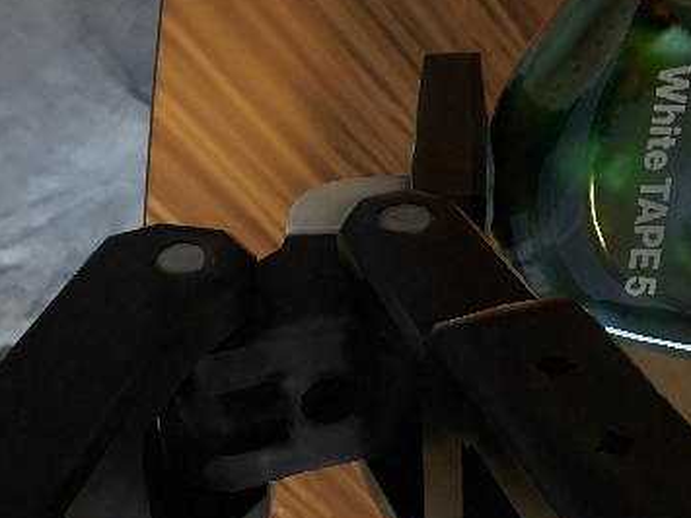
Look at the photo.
Please report the distance between the lens and the point at (x=643, y=333). Report lengths in m. No need to be exact. about 0.16 meters
Estimate depth: the point at (x=510, y=18). Report lengths in m. No need to be exact. about 0.31 meters
Estimate depth: the point at (x=189, y=306). Report lengths in m. No need to be exact. about 0.11 meters
